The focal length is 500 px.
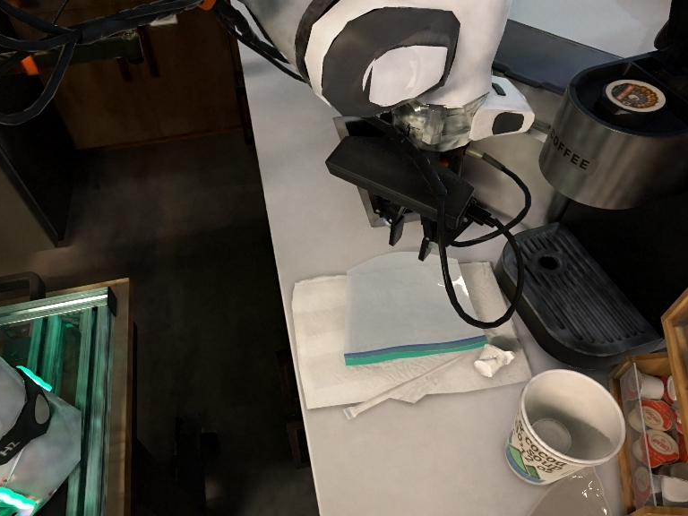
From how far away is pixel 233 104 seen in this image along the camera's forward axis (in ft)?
7.033

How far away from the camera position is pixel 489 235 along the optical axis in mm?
428

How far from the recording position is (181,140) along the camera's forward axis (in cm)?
229.5

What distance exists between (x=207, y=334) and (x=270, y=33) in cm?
136.0

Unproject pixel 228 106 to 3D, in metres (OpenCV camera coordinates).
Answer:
(-0.498, -0.656, 2.145)

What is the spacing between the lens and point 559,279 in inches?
26.62

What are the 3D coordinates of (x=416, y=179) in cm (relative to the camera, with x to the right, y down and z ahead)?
(6.2, -6.8, 44.7)

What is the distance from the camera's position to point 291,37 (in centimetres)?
39.3

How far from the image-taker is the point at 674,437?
1.835ft

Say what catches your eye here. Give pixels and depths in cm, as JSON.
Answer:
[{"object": "coffee pod", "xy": [629, 89], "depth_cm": 50.6}, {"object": "paper cup", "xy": [587, 421], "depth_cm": 52.5}, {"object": "drip tray", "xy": [599, 325], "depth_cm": 63.5}]

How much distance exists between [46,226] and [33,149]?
28.5 centimetres

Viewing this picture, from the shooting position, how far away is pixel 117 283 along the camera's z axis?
2.799 feet

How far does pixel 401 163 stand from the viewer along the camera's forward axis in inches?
17.96

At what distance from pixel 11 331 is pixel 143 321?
0.929m

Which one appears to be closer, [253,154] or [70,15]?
[70,15]

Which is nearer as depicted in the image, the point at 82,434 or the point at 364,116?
the point at 364,116

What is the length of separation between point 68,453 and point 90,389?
116 mm

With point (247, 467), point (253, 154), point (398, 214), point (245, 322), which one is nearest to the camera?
point (398, 214)
